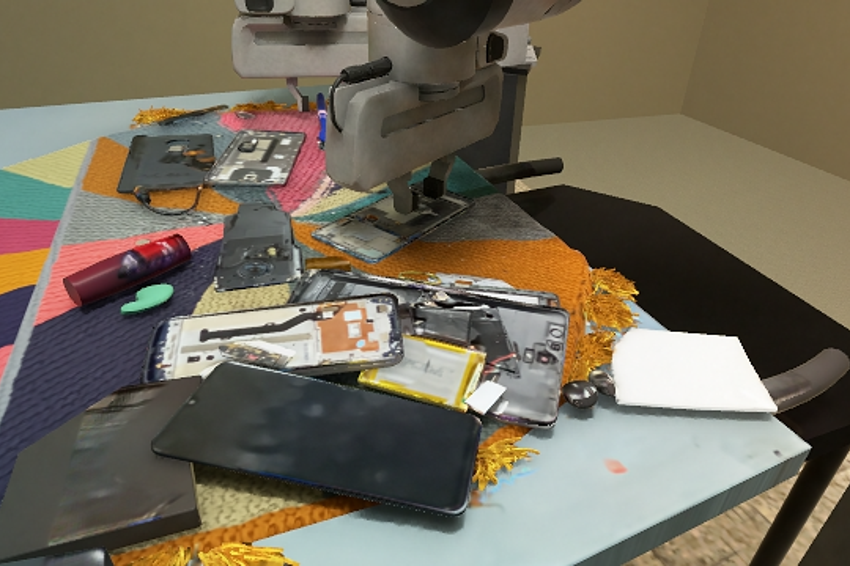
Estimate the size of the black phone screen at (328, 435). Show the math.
True span ≈ 15.9 cm
Opposite edges: (182, 404), (475, 466)
Apparent span = √((475 − 182)² + (466 − 404)²) = 299 px
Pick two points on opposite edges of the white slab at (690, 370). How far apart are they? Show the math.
True span ≈ 9.4 cm
Opposite edges: (611, 365), (757, 375)
Apparent span = √((757 − 611)² + (375 − 365)²) = 146 px
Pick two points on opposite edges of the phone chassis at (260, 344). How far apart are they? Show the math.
True span ≈ 15.8 cm
Opposite edges: (145, 358), (401, 328)
Apparent span = √((401 − 145)² + (358 − 328)²) = 258 px
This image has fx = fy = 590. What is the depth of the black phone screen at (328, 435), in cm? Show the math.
Depth = focal length × true span ÷ apparent span = 590 × 15.9 ÷ 299 = 31.4 cm
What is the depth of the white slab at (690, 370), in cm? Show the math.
Depth = focal length × true span ÷ apparent span = 590 × 9.4 ÷ 146 = 38.0 cm
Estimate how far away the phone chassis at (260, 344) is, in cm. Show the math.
Depth = focal length × true span ÷ apparent span = 590 × 15.8 ÷ 258 = 36.1 cm
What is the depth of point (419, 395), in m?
0.34
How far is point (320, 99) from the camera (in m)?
0.81
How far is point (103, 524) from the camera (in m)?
0.26
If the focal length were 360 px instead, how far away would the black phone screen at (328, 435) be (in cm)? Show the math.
Depth = focal length × true span ÷ apparent span = 360 × 15.9 ÷ 299 = 19.1 cm
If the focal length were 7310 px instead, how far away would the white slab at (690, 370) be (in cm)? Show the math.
Depth = focal length × true span ÷ apparent span = 7310 × 9.4 ÷ 146 = 470.6 cm
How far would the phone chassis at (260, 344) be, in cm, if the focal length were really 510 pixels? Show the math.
Depth = focal length × true span ÷ apparent span = 510 × 15.8 ÷ 258 = 31.2 cm
